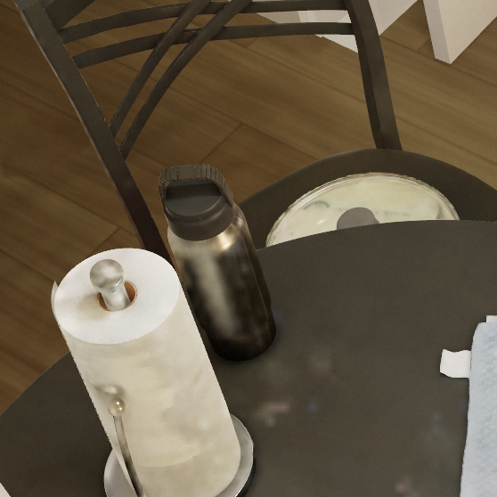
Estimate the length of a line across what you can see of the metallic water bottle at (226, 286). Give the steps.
True span ≈ 8.6 cm
Edge pixels: (189, 299), (263, 274)
Span in pixels = √((263 - 189)² + (299 - 274)²) = 78 px
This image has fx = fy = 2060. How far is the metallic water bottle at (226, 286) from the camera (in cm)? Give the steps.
Depth = focal length · true span / span in pixels = 2060 · 8.6 / 78 = 227.1 cm
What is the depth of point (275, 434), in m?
2.28
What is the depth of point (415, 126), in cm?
364.0
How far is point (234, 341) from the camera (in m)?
2.32
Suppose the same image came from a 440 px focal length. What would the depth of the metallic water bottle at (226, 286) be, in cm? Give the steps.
Depth = focal length · true span / span in pixels = 440 · 8.6 / 78 = 48.5 cm
